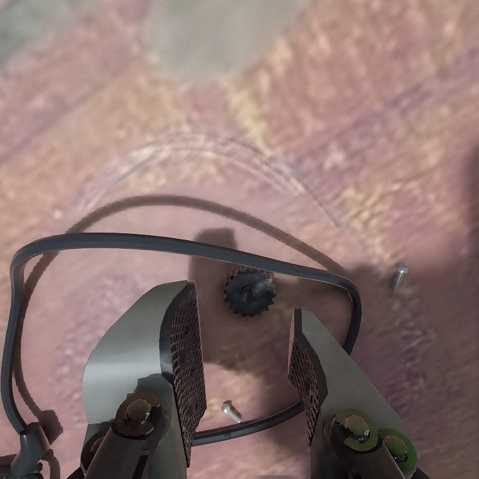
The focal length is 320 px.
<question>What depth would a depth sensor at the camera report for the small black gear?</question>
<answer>5.0 inches</answer>
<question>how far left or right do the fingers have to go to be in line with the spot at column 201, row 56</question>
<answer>left 0.6 inches</answer>
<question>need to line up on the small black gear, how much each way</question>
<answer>right 0.2 inches and up 0.3 inches</answer>
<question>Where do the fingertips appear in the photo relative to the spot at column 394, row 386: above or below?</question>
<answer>above</answer>
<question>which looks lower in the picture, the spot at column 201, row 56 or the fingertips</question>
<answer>the fingertips</answer>
